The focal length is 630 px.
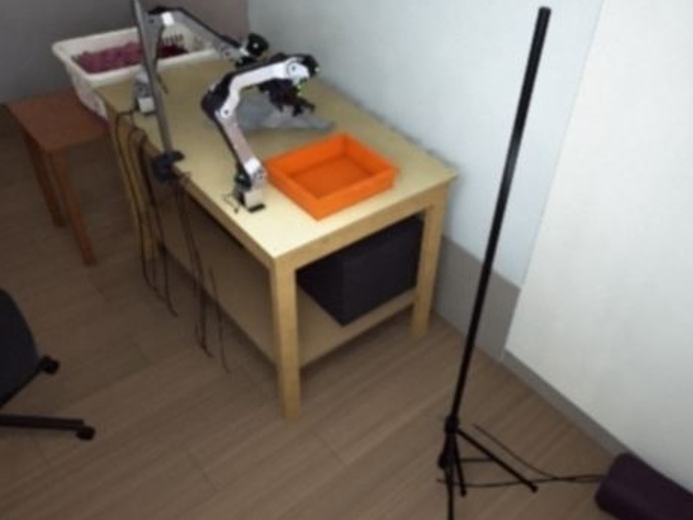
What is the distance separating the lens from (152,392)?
2540mm

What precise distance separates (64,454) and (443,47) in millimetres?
1937

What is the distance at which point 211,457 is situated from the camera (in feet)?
7.63

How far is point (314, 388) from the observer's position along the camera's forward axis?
255.0 cm

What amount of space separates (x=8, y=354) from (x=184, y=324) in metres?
0.81

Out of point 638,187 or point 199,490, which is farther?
point 199,490

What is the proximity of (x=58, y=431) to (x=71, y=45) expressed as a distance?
1525mm

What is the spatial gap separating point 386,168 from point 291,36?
1.18 metres

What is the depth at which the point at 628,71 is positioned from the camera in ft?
5.39

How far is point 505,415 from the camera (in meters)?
2.44

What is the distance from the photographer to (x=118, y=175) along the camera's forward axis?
11.892 feet

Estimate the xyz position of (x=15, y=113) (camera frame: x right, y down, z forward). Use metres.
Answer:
(-1.315, -0.599, 2.821)

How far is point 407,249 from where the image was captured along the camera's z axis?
241.5cm

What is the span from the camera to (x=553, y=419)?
2.42m

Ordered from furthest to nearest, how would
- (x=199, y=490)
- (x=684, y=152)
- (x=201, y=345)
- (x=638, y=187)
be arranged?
(x=201, y=345)
(x=199, y=490)
(x=638, y=187)
(x=684, y=152)

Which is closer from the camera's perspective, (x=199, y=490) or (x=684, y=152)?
(x=684, y=152)

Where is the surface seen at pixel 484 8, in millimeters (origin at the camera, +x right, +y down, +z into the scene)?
(457, -812, 1981)
